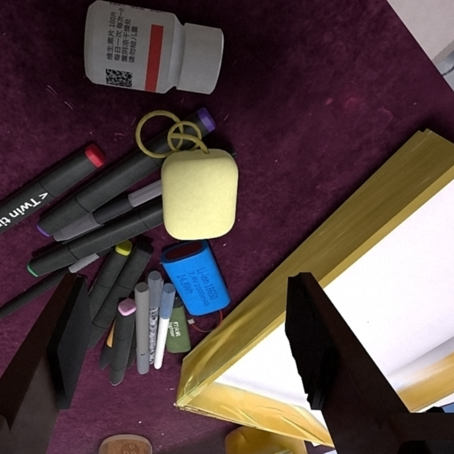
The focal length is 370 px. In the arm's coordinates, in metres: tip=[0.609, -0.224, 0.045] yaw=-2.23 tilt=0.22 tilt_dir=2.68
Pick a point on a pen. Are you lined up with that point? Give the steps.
Pen: at (141, 194)
Spot straight below the gripper: (177, 174)
Offset right in the picture ~ -0.023 m
Offset up in the picture ~ -0.029 m
Picture right, in the arm's axes = (cos(yaw), sin(yaw)) = (cos(-2.23), sin(-2.23)) = (-0.612, -0.790)
Picture up, in the arm's axes = (-sin(yaw), cos(yaw)) = (0.790, -0.612)
Move = offset right * picture right + offset up * picture up = -0.023 * (-0.612, -0.790) + (-0.029) * (0.790, -0.612) = (-0.009, 0.036) m
New position = tip + move = (0.609, -0.224) + (-0.009, 0.036) = (0.600, -0.188) m
Distance to move = sqrt((-0.009)**2 + 0.036**2) = 0.037 m
Lined up (within 0.02 m)? 0.037 >= 0.02, so no
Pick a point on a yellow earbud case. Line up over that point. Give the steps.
Yellow earbud case: at (188, 203)
Spot straight below the gripper: (177, 174)
Offset right in the picture ~ 0.006 m
Offset up in the picture ~ -0.018 m
Picture right, in the arm's axes = (cos(yaw), sin(yaw)) = (cos(-2.23), sin(-2.23)) = (-0.612, -0.790)
Picture up, in the arm's axes = (-sin(yaw), cos(yaw)) = (0.790, -0.612)
Move = offset right * picture right + offset up * picture up = 0.006 * (-0.612, -0.790) + (-0.018) * (0.790, -0.612) = (-0.018, 0.006) m
New position = tip + move = (0.609, -0.224) + (-0.018, 0.006) = (0.591, -0.218) m
Distance to move = sqrt((-0.018)**2 + 0.006**2) = 0.019 m
Lined up before moving (within 0.02 m)? 0.019 < 0.02, so yes
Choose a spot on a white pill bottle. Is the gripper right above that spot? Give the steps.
White pill bottle: at (149, 54)
Spot straight below the gripper: (177, 174)
Offset right in the picture ~ -0.013 m
Offset up in the picture ~ 0.064 m
Picture right, in the arm's axes = (cos(yaw), sin(yaw)) = (cos(-2.23), sin(-2.23)) = (-0.612, -0.790)
Picture up, in the arm's axes = (-sin(yaw), cos(yaw)) = (0.790, -0.612)
Move = offset right * picture right + offset up * picture up = -0.013 * (-0.612, -0.790) + 0.064 * (0.790, -0.612) = (0.059, -0.029) m
New position = tip + move = (0.609, -0.224) + (0.059, -0.029) = (0.668, -0.253) m
Distance to move = sqrt(0.059**2 + (-0.029)**2) = 0.066 m
Lined up (within 0.02 m)? 0.066 >= 0.02, so no
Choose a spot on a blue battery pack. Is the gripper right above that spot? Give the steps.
Blue battery pack: at (199, 260)
Spot straight below the gripper: (177, 174)
Offset right in the picture ~ 0.017 m
Offset up in the picture ~ -0.082 m
Picture right, in the arm's axes = (cos(yaw), sin(yaw)) = (cos(-2.23), sin(-2.23)) = (-0.612, -0.790)
Picture up, in the arm's axes = (-sin(yaw), cos(yaw)) = (0.790, -0.612)
Move = offset right * picture right + offset up * picture up = 0.017 * (-0.612, -0.790) + (-0.082) * (0.790, -0.612) = (-0.075, 0.037) m
New position = tip + move = (0.609, -0.224) + (-0.075, 0.037) = (0.534, -0.187) m
Distance to move = sqrt((-0.075)**2 + 0.037**2) = 0.084 m
Lined up (within 0.02 m)? 0.084 >= 0.02, so no
